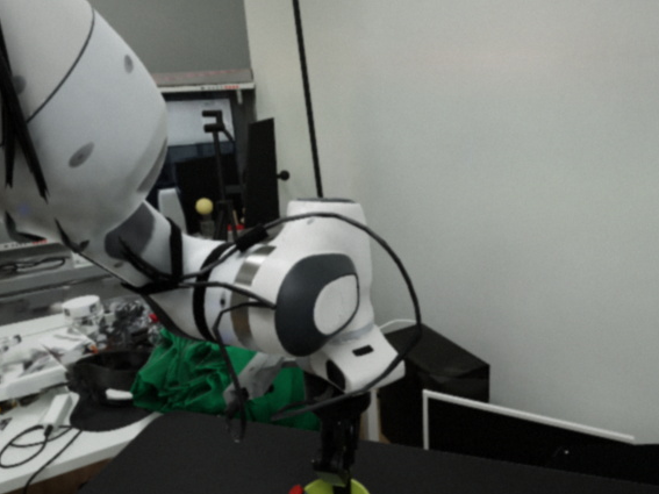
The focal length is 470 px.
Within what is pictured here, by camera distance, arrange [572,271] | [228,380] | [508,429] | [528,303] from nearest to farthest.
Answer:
[228,380] → [508,429] → [572,271] → [528,303]

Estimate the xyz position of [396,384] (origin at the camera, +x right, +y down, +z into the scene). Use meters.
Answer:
(0.246, 0.500, 1.704)

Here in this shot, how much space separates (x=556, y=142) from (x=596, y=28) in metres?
0.292

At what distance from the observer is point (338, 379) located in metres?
0.445

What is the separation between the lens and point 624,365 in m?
1.252

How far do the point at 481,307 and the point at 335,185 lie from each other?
1.076m

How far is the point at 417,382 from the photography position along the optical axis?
5.146ft

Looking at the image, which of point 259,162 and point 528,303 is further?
point 259,162

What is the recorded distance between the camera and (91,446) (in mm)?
915

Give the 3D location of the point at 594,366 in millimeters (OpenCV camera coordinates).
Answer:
(764, 345, 1333)

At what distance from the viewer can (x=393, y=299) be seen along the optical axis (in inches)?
86.03

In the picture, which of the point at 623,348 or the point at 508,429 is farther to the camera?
the point at 623,348

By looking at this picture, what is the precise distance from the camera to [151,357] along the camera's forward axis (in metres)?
1.028

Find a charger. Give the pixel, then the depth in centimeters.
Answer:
(61, 413), 99.2 centimeters

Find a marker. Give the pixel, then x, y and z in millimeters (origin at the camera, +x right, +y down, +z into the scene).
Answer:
(295, 493), at (-36, 268, 510)

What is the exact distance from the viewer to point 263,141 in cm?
233.2

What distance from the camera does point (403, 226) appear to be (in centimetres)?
200.4

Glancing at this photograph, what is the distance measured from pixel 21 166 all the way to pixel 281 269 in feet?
0.684

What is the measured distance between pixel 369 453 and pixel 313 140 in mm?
1339
